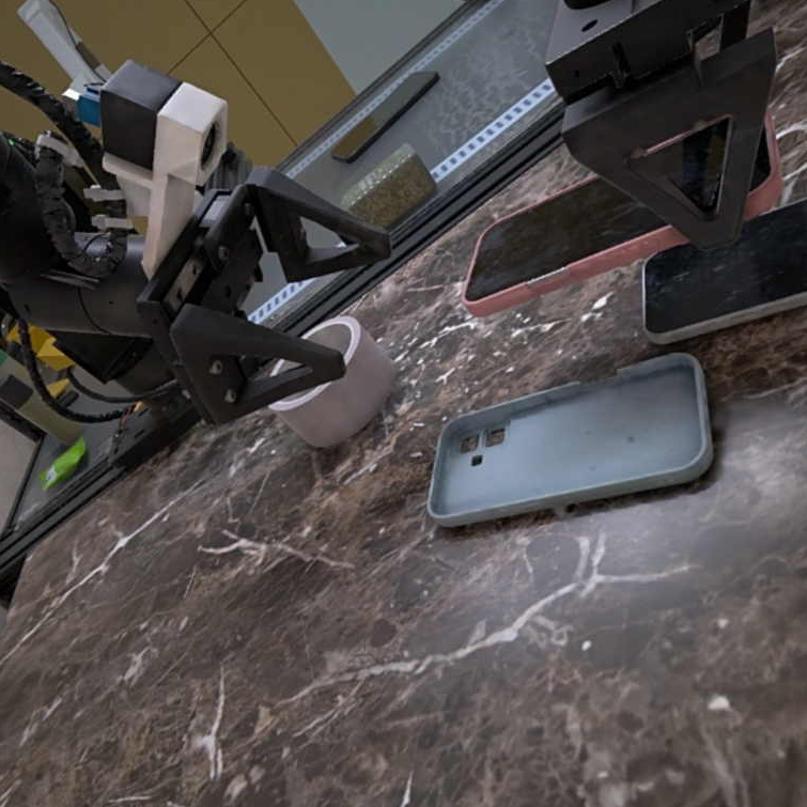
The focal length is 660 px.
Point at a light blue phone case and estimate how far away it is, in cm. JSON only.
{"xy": [631, 441], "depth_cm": 32.9}
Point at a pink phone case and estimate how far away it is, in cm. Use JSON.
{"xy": [497, 304], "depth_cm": 33.2}
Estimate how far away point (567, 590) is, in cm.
30.4
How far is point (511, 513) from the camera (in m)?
0.343
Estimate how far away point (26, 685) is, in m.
0.546
